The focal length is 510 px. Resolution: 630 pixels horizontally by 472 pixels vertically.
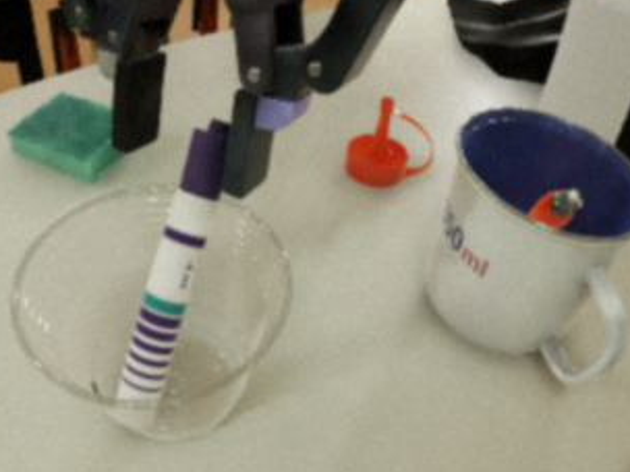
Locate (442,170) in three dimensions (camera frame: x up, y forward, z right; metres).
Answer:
(0.045, 0.347, 0.089)

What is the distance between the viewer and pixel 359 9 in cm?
12.5

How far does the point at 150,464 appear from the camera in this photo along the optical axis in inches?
7.29

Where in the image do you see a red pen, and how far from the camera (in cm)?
(556, 210), 16.8 cm

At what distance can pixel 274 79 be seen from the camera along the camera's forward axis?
0.476 ft

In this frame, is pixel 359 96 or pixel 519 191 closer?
pixel 519 191

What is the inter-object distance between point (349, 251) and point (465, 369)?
0.302 ft

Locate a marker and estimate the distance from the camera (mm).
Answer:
(197,210), 177 mm

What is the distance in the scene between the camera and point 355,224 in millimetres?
299

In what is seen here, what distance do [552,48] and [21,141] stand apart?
1.458ft

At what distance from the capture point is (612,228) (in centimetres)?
22.5

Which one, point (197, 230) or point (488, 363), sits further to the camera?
point (488, 363)

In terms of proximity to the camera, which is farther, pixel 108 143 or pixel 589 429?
pixel 108 143

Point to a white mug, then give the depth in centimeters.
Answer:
(504, 168), 26.2 centimeters

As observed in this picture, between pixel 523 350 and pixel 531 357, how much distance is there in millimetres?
12

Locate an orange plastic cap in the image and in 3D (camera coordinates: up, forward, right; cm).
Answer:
(382, 156), at (5.1, 32.5, 4.4)

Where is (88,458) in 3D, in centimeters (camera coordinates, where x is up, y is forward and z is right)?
(-9.3, 18.2, -9.1)

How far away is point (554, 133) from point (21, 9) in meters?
0.51

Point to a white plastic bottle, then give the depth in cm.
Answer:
(622,32), 20.5 cm

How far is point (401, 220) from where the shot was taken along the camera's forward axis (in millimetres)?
305

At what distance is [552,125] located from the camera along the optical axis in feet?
0.79

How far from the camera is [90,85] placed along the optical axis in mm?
392

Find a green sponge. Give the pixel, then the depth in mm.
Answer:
(71,137), 302 mm
